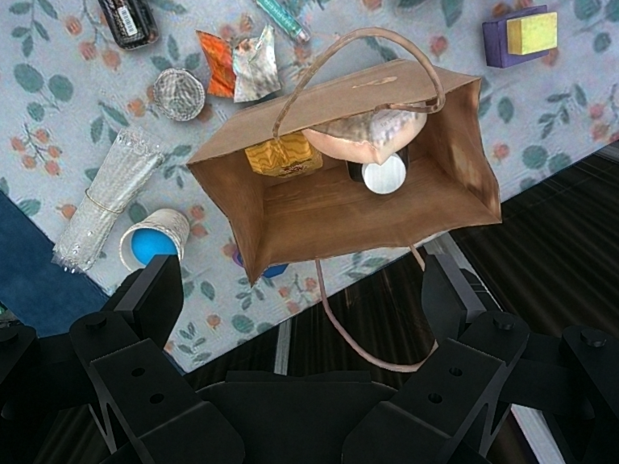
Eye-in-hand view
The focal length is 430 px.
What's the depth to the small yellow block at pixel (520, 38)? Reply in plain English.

The estimated depth of the small yellow block at pixel (520, 38) from the camera is 43.6 centimetres.

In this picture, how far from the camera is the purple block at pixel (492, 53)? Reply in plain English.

The purple block at pixel (492, 53) sits 49.2 centimetres from the camera.

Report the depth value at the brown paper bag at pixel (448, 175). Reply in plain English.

Along the camera's viewing axis, the brown paper bag at pixel (448, 175) is 43.1 centimetres out.

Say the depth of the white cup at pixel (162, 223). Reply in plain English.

The z-distance from the camera to the white cup at pixel (162, 223) is 52.9 centimetres.

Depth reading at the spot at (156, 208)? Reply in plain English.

From the lens, the spot at (156, 208) is about 58.9 centimetres away.

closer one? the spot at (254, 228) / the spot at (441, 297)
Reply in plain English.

The spot at (254, 228) and the spot at (441, 297) differ in depth, and the closer of them is the spot at (441, 297).

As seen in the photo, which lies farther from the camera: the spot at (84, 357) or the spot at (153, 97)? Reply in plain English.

Comparing the spot at (84, 357) with the spot at (153, 97), the object at greater depth is the spot at (153, 97).

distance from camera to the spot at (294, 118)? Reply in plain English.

The camera sees the spot at (294, 118) at a depth of 33.5 centimetres.

